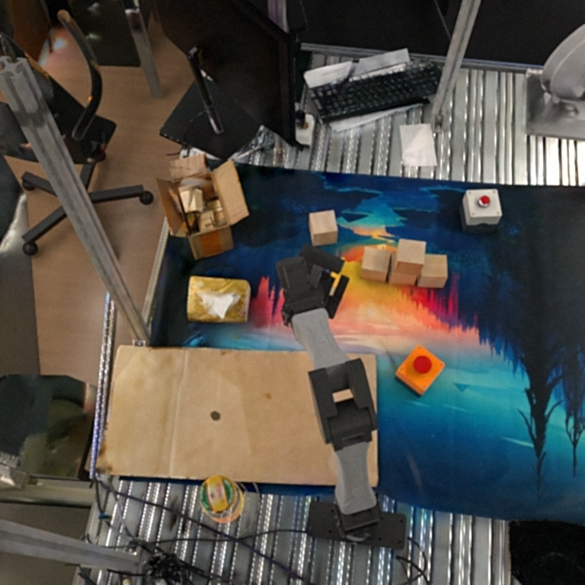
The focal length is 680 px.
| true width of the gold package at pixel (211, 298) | 0.14 m. |
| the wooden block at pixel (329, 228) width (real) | 0.06 m. |
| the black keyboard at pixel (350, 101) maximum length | 0.37 m. |
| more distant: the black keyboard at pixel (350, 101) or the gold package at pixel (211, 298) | The black keyboard. |
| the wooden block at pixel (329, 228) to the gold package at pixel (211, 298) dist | 0.33 m. |
